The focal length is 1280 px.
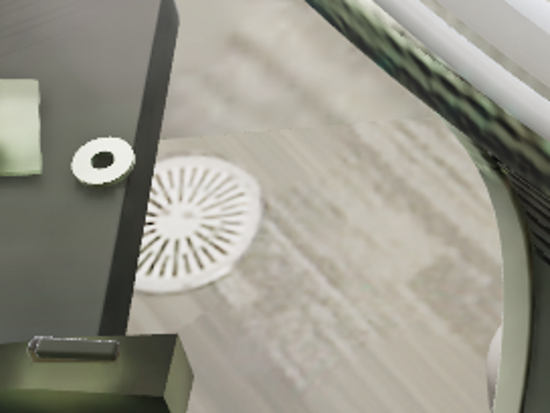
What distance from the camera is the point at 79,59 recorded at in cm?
45.3

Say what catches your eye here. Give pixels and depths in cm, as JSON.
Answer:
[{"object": "washer", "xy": [92, 177], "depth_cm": 41.3}]

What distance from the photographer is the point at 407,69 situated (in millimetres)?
358

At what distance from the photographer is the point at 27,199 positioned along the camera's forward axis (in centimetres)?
41.5

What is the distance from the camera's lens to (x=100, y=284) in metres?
0.388

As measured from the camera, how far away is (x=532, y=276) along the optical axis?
0.708m

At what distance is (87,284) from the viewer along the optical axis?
0.389 metres

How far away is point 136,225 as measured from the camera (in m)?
0.419

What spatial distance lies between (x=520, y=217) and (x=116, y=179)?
30.9 cm

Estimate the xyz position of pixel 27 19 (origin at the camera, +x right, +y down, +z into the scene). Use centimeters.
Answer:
(-8.6, -6.6, 47.1)

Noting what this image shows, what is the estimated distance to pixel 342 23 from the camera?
379 millimetres

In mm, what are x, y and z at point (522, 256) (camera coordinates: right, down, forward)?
(136, 27, 699)
